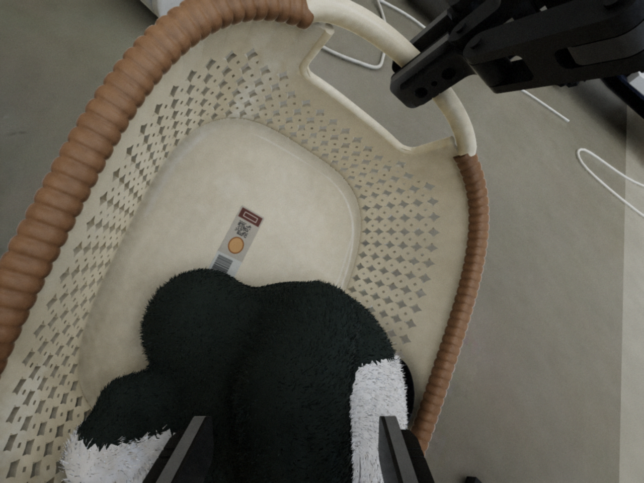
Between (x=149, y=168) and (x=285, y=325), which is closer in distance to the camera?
(x=285, y=325)

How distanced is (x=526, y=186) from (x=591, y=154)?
435 mm

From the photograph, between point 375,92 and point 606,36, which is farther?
point 375,92

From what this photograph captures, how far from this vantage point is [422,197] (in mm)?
258

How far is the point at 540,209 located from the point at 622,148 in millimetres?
740

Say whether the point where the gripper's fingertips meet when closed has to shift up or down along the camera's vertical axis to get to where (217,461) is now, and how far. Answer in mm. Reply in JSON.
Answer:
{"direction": "down", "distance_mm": 21}

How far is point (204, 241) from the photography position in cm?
24.8

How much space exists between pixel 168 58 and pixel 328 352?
0.137 metres

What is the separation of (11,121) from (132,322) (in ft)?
0.831

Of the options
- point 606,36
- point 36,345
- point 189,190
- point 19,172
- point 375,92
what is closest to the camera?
point 606,36

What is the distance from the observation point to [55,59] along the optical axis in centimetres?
37.3

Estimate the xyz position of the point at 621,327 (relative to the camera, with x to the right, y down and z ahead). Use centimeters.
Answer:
(51.0, 14.7, 57.7)

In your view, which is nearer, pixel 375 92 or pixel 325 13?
pixel 325 13

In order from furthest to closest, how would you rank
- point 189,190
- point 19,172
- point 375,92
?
point 375,92 → point 19,172 → point 189,190

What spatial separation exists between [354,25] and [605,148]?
1218 mm

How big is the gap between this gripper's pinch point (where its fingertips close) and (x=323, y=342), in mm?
40

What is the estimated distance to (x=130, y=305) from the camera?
0.226 metres

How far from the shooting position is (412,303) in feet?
0.843

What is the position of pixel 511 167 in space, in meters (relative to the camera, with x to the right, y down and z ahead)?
(0.395, -0.154, 0.704)

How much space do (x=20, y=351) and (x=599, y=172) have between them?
117.6 centimetres

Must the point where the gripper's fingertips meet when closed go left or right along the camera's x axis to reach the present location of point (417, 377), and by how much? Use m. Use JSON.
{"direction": "right", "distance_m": 0.078}

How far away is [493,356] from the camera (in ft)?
1.393

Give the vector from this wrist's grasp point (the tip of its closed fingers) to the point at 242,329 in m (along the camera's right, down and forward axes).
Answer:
(-0.031, -0.037, 0.031)

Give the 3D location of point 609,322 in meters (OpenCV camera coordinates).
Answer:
(0.483, 0.137, 0.570)

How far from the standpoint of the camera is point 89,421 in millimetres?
158

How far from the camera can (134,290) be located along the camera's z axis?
0.742ft

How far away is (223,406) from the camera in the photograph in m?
0.164
